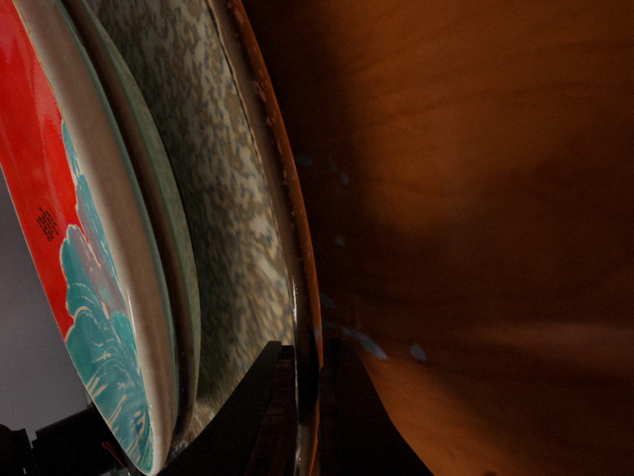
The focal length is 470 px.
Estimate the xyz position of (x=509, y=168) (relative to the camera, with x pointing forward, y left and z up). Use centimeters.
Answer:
(7.2, -2.9, 1.1)

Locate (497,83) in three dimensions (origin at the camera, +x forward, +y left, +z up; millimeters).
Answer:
(70, -26, 23)

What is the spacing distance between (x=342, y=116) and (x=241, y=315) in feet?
0.251

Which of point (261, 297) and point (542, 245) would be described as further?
point (261, 297)

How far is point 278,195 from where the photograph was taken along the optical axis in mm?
84

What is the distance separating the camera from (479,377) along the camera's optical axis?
0.289 feet

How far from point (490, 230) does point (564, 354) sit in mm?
22

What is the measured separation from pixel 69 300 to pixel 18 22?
5.84 inches

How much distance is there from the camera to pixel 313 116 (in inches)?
4.16

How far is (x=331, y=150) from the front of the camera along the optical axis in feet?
0.341

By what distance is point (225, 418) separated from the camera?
0.221 ft

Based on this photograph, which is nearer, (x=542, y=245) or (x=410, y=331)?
(x=542, y=245)

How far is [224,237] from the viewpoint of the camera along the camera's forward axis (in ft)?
0.470

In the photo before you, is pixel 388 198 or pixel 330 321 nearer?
pixel 388 198

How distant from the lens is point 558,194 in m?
0.067

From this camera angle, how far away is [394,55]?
8.3 cm

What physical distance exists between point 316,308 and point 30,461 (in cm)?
44.2
